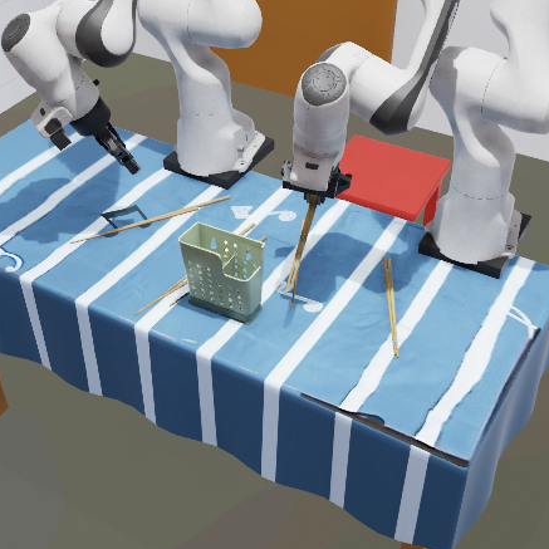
Q: I need to know if point column 77, row 27 is closer than 0.6 meters to the camera.
A: no
Q: How far is the light green perforated chopstick holder at column 214, row 279 from where the picture was taken?
A: about 1.46 meters
Q: Given point column 363, row 184 and point column 201, row 6, return the one closer to the camera.
A: point column 201, row 6
